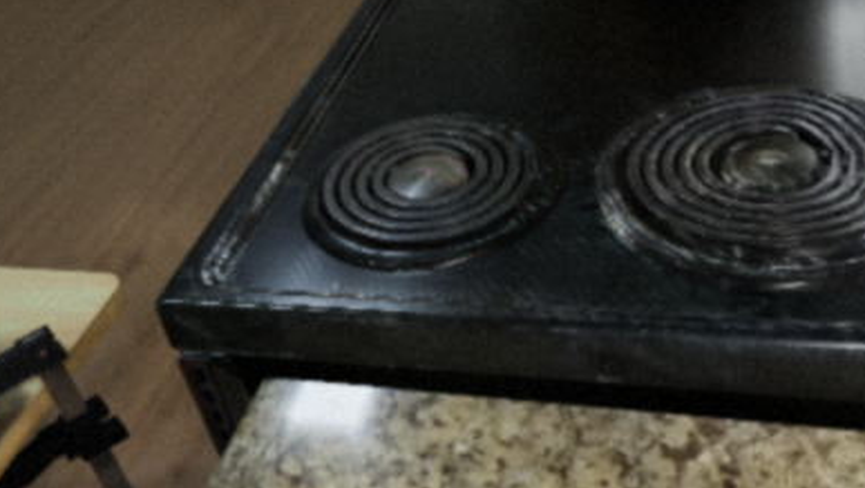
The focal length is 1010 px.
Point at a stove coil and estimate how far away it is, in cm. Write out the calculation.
Position in the image: (445, 191)
Edges: (324, 181), (531, 181)
Span in the image = 531 - 324 = 207 px
True span: about 14.9 cm
Depth = focal length * true span / span in the image = 1010 * 14.9 / 207 = 72.7 cm
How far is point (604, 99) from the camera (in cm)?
78.4
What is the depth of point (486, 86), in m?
0.826
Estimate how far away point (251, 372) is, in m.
0.670
